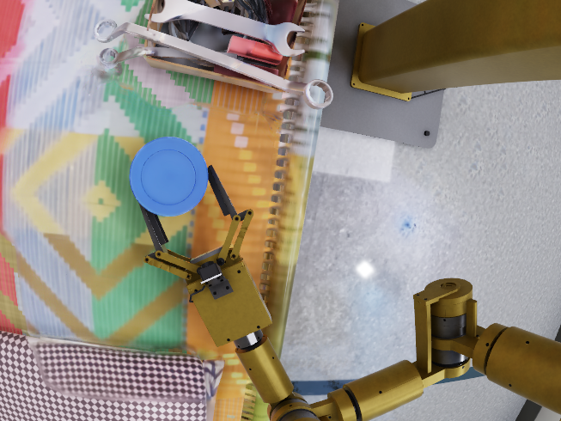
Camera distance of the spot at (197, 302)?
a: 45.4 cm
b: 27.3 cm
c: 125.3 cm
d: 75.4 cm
a
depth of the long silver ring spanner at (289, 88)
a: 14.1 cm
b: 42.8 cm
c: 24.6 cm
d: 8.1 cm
b
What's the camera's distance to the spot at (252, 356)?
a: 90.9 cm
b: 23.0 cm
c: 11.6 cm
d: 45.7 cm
d
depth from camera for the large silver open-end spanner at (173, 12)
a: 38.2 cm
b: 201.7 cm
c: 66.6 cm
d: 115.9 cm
a
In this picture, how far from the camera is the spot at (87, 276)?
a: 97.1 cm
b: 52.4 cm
b
